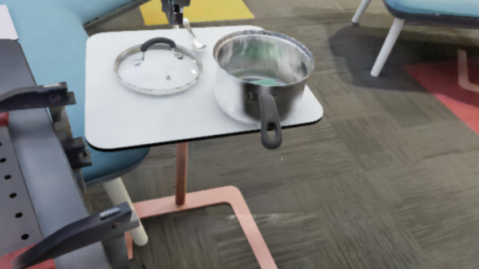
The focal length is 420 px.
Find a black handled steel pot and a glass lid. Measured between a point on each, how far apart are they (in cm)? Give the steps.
Black handled steel pot: at (283, 56), depth ≈ 80.6 cm
Glass lid: at (145, 67), depth ≈ 78.3 cm
Gap in the image plane ≈ 25.8 cm
Depth gap = 80.6 - 78.3 = 2.3 cm
Total distance = √(gap in the image plane² + depth gap²) = √(25.8² + 2.3²) = 25.9 cm
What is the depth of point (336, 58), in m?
2.16
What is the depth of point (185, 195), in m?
1.31
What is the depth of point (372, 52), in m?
2.26
